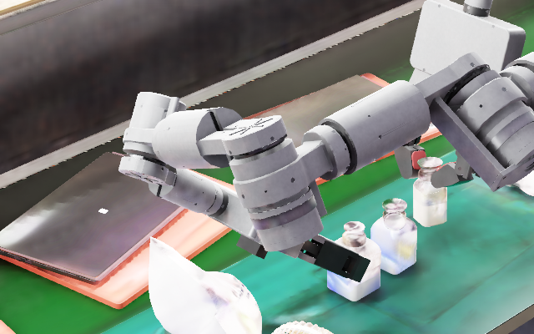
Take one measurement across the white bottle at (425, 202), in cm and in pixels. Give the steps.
Physical span ≈ 5.5 cm
Edges: (413, 202), (446, 202)
Span in pixels = 446 − 413 = 33 px
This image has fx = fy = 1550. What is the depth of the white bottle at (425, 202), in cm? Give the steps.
Distance = focal length × physical span ÷ span in pixels = 1550 × 5.5 ÷ 33 = 258.3 cm
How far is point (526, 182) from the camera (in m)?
2.69
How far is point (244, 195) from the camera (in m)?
1.77
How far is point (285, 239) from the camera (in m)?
1.77
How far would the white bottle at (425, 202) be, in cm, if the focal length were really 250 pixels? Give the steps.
Distance = focal length × physical span ÷ span in pixels = 250 × 5.5 ÷ 33 = 41.7 cm
